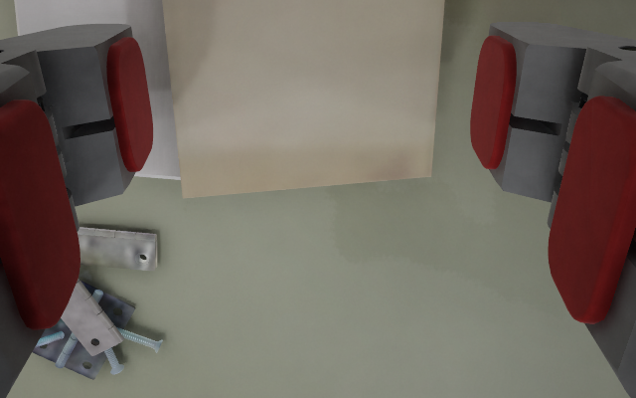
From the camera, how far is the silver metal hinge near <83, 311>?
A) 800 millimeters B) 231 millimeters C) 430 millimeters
B) 231 millimeters
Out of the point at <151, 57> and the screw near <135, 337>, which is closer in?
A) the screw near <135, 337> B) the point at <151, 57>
B) the point at <151, 57>
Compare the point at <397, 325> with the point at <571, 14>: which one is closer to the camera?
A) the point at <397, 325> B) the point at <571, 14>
B) the point at <571, 14>
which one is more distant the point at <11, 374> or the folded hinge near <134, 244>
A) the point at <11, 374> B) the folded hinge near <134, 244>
B) the folded hinge near <134, 244>
